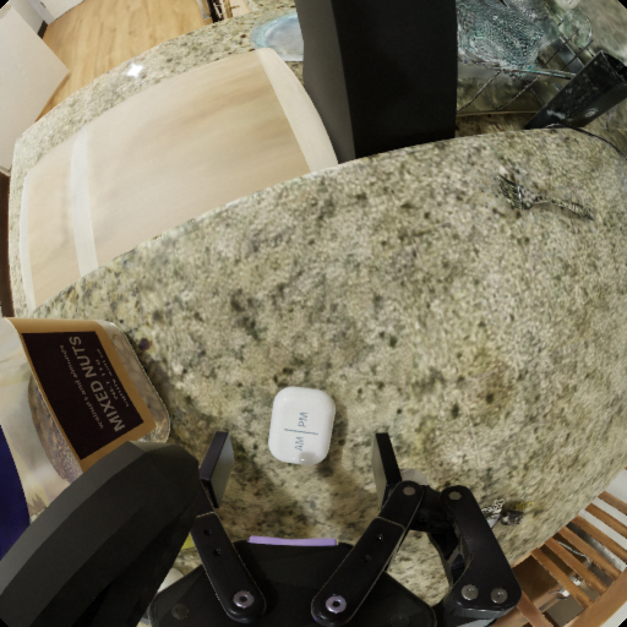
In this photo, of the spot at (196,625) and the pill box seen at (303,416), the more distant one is the pill box seen at (303,416).
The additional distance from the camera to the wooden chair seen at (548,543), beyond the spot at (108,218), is 123 mm.
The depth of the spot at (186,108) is 319 mm.
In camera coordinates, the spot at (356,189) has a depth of 229 mm.
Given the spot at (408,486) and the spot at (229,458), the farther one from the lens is the spot at (229,458).
